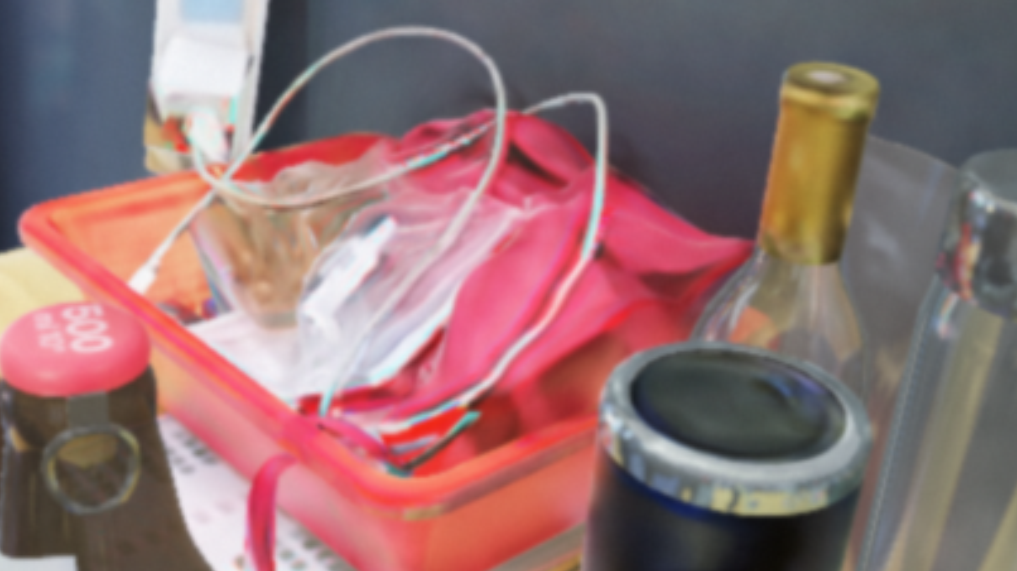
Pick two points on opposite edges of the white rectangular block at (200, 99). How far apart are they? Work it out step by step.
Actual size ≈ 5.0 cm
Opposite edges: (149, 89), (246, 109)
Size in pixels = √((246 - 149)² + (109 - 89)²) = 99 px
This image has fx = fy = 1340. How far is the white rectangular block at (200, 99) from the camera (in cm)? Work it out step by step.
Distance = focal length · actual size / size in pixels = 1340 · 5.0 / 99 = 67.7 cm
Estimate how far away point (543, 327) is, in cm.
48.5
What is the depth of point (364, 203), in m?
0.610
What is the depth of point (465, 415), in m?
0.484
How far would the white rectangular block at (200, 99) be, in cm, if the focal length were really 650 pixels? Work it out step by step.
Distance = focal length · actual size / size in pixels = 650 · 5.0 / 99 = 32.8 cm
